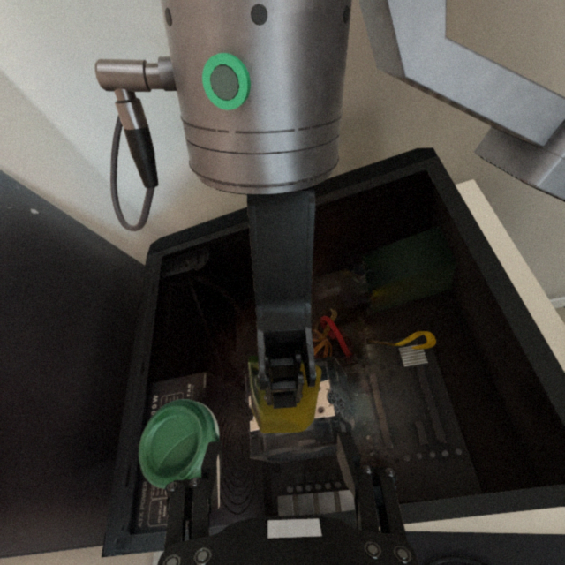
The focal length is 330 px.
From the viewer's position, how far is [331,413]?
0.315m

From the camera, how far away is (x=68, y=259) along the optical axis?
41.0 centimetres

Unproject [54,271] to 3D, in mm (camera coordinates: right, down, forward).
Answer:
(-267, -13, 389)

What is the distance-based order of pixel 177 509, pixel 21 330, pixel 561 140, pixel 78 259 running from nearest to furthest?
pixel 561 140, pixel 177 509, pixel 21 330, pixel 78 259

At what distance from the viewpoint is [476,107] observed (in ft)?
0.366

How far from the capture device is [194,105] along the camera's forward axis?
0.100 m

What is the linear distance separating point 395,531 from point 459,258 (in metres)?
0.351

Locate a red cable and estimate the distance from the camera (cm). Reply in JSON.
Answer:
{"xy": [346, 352], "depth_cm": 43.7}

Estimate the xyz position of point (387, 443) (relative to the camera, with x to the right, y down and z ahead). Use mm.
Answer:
(124, 191, 393)

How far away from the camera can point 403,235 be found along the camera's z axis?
0.502m

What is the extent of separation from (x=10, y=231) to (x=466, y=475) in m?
0.564

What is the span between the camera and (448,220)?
40.7cm

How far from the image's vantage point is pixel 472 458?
0.375 m

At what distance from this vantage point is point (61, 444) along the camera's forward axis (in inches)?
13.08

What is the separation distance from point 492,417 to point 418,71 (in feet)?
1.362

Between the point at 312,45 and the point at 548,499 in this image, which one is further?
the point at 548,499

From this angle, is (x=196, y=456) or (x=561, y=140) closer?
(x=561, y=140)

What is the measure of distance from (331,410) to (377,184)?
10.41 inches
